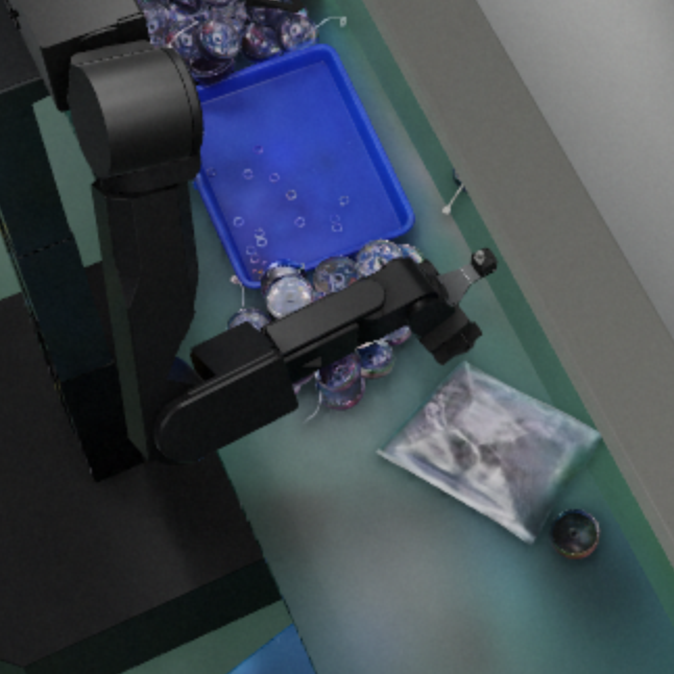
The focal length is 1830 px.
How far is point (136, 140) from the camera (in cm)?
187.8
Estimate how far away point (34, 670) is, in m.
2.761
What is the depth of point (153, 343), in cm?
200.2
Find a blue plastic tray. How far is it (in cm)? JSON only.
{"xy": [263, 105], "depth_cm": 264.1}
